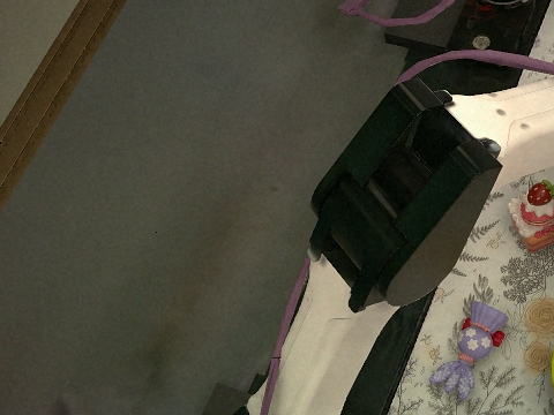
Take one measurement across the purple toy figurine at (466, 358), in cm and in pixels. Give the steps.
Actual size ≈ 8.9 cm
Edges: (447, 392), (494, 309)
Size in the image = √((494 − 447)² + (392 − 309)²) = 95 px
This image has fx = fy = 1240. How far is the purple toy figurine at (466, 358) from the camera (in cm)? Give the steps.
Depth = focal length × actual size ÷ size in the image = 1240 × 8.9 ÷ 95 = 116.2 cm
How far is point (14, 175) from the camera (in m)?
1.353
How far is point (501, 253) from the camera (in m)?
1.212
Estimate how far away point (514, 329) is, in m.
1.171
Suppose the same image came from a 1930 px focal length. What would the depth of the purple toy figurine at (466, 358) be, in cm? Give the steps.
Depth = focal length × actual size ÷ size in the image = 1930 × 8.9 ÷ 95 = 180.8 cm
